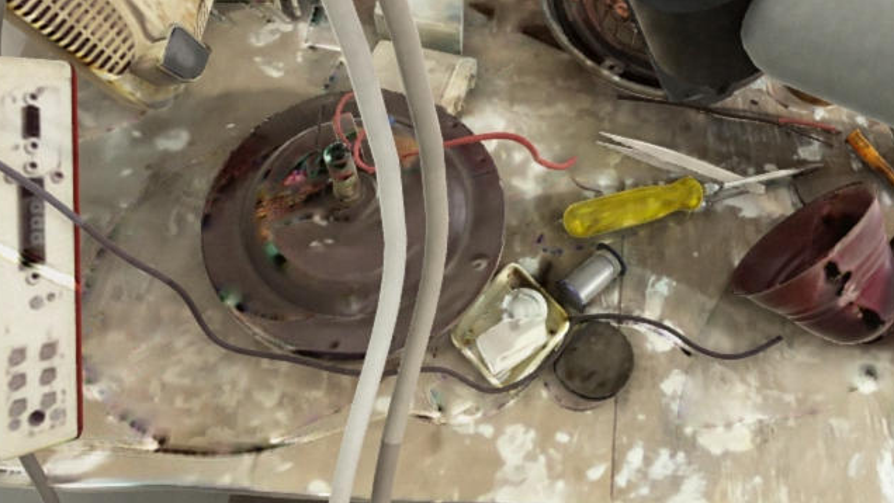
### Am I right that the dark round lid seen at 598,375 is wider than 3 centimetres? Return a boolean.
True

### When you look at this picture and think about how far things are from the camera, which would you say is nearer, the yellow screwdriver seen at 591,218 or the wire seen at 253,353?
The wire.

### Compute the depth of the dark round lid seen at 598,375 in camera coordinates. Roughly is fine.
54 centimetres.

